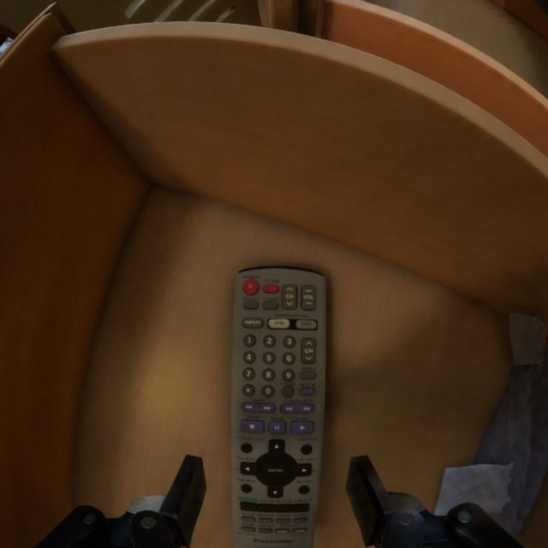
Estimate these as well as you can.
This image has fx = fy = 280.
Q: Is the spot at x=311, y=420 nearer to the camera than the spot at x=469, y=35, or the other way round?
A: Checking the spot at x=469, y=35 against the spot at x=311, y=420, the one with less depth is the spot at x=311, y=420.
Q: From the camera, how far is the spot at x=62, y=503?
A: Looking through the camera, the spot at x=62, y=503 is about 127 millimeters away.
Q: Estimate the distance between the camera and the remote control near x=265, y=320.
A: The distance between the lens and the remote control near x=265, y=320 is 147 millimeters.
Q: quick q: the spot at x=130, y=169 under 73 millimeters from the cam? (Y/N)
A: N.
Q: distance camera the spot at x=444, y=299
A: Relative to the camera, the spot at x=444, y=299 sits at a depth of 166 millimeters.
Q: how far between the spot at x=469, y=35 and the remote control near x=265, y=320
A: Measured point to point, the spot at x=469, y=35 and the remote control near x=265, y=320 are 352 millimeters apart.
